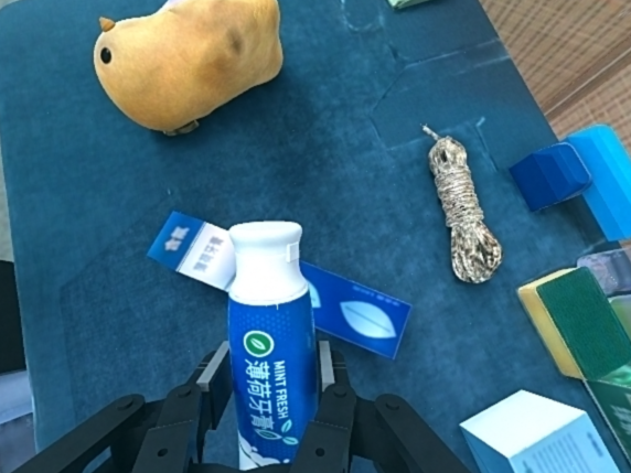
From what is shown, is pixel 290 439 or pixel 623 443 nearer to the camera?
pixel 290 439

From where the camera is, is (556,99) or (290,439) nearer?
(290,439)

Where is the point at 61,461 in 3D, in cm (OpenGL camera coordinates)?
(-7.1, -6.3, -6.6)

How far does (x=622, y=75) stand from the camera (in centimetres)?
82.0

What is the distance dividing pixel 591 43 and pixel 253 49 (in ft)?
3.452

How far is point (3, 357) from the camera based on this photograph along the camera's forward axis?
11.69 inches

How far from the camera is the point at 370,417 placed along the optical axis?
0.089 meters

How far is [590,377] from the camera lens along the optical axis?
0.269 metres

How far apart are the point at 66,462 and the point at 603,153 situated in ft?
1.537

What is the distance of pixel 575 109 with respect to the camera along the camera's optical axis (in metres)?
0.945

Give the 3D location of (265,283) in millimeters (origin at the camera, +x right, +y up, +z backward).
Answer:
(-21, -21, -106)

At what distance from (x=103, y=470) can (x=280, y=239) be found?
0.328 feet

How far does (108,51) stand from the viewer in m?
0.255

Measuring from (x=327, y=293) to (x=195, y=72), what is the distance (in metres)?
0.260

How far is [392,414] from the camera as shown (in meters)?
0.085

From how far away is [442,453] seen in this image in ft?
0.232

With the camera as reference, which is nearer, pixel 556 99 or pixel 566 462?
pixel 566 462
